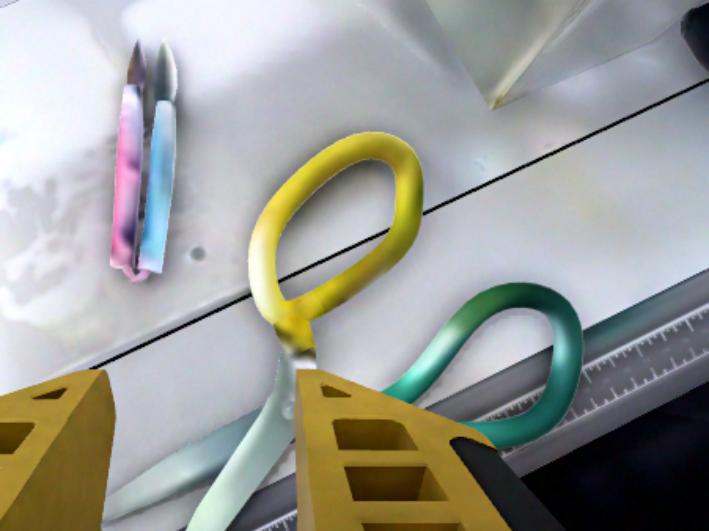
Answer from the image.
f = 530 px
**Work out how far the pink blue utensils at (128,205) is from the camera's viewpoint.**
8.5 inches.

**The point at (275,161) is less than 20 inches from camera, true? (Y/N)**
Y.

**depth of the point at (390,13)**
10.5 inches.

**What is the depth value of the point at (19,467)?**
2.3 inches.

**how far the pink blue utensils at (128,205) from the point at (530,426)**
7.5 inches.

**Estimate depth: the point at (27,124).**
8.8 inches.

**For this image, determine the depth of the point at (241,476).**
8.1 inches.

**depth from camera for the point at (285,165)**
9.5 inches.

